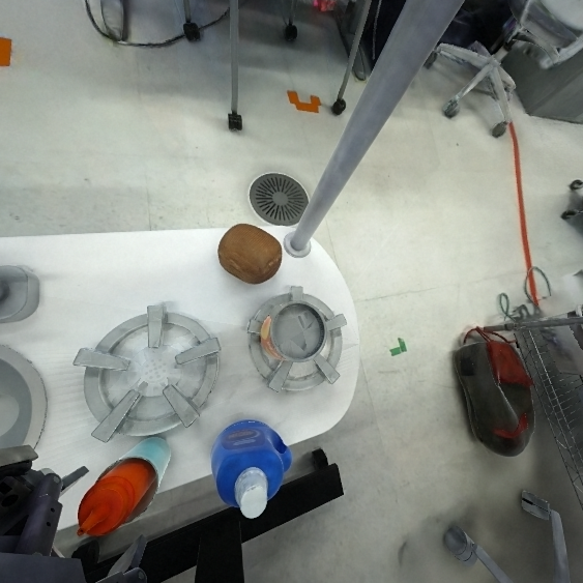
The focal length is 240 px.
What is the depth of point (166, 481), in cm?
25.5
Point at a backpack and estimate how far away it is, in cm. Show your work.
Location: (492, 380)
Endpoints: (466, 399), (532, 381)
Size in the image = √((532 - 466)² + (399 - 381)²) = 68 px
True size ≈ 24.0 cm
Depth = focal length · true size / size in the image = 240 · 24.0 / 68 = 84.7 cm
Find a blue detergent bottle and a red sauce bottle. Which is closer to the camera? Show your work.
Blue detergent bottle: pixel (259, 438), depth ≈ 23.6 cm
Red sauce bottle: pixel (101, 504), depth ≈ 16.7 cm
Depths: 16.7 < 23.6
Closer to the camera: red sauce bottle
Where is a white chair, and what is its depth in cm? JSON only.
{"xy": [537, 26], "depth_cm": 107.3}
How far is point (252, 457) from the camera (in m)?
0.20
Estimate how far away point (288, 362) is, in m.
0.30
